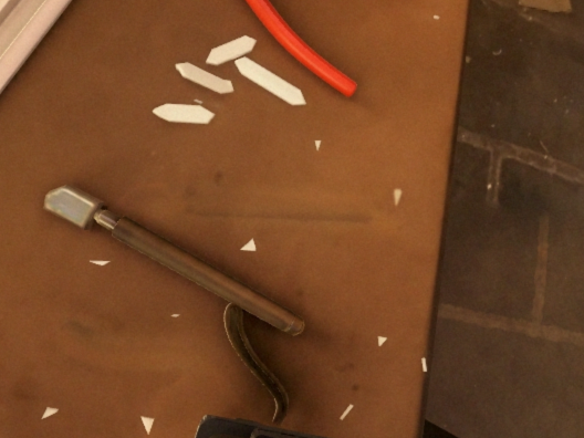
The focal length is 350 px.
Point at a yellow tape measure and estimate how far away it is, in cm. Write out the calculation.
Position in the image: (232, 319)
Opposite edges: (227, 306), (284, 417)
Size in the image = √((284 - 227)² + (417 - 306)²) = 125 px
Actual size ≈ 7.8 cm
Depth = focal length · actual size / size in the image = 350 · 7.8 / 125 = 21.8 cm
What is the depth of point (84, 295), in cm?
20.6
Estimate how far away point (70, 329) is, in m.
0.203
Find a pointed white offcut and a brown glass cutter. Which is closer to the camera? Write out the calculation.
Pointed white offcut: at (248, 65), depth ≈ 24.2 cm
Brown glass cutter: at (180, 261), depth ≈ 20.8 cm
Compare the depths: 20.8 < 24.2
Closer: brown glass cutter
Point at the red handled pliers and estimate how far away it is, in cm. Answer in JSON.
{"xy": [274, 24], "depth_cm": 24.1}
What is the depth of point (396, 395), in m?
0.248
